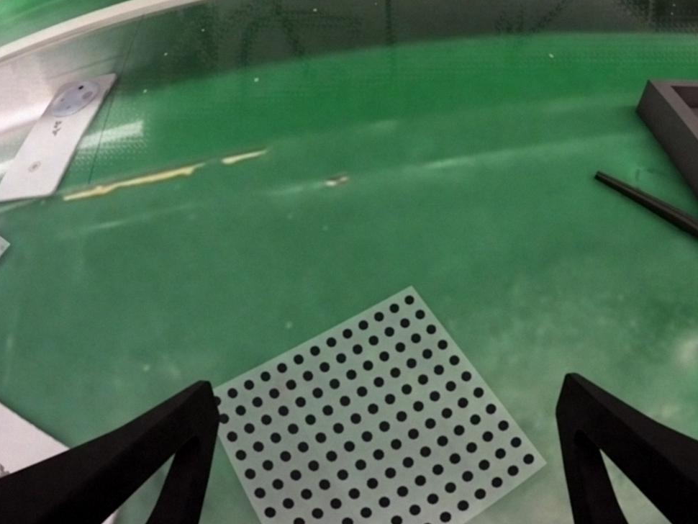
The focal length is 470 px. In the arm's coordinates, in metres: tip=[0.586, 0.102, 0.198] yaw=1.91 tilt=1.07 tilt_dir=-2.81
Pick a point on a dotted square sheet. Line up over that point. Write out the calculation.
Dotted square sheet: pixel (384, 382)
Spot straight below the gripper: (386, 466)
Error right in the image ≈ -0.001 m
Error up in the image ≈ 0.040 m
Image right, in the arm's axes = (cos(yaw), sin(yaw)) = (cos(1.91), sin(1.91)) = (-0.333, 0.943)
Image up, in the arm's axes = (-sin(yaw), cos(yaw)) = (-0.943, -0.333)
Move = error right × image right + error up × image up = -0.001 × (-0.333, 0.943) + 0.040 × (-0.943, -0.333) = (-0.037, -0.014) m
New position = tip + move = (0.586, 0.102) + (-0.037, -0.014) = (0.549, 0.088) m
Distance to move = √((-0.037)² + (-0.014)²) = 0.040 m
Already lined up (within 0.02 m)? 0.040 ≥ 0.02, so no
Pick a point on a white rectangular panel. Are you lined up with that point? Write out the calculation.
White rectangular panel: pixel (44, 147)
Spot straight below the gripper: (386, 466)
Error right in the image ≈ -0.294 m
Error up in the image ≈ 0.221 m
Image right, in the arm's axes = (cos(yaw), sin(yaw)) = (cos(1.91), sin(1.91)) = (-0.333, 0.943)
Image up, in the arm's axes = (-sin(yaw), cos(yaw)) = (-0.943, -0.333)
Move = error right × image right + error up × image up = -0.294 × (-0.333, 0.943) + 0.221 × (-0.943, -0.333) = (-0.111, -0.351) m
New position = tip + move = (0.586, 0.102) + (-0.111, -0.351) = (0.475, -0.249) m
Distance to move = √((-0.111)² + (-0.351)²) = 0.368 m
Lined up (within 0.02 m)? 0.368 ≥ 0.02, so no
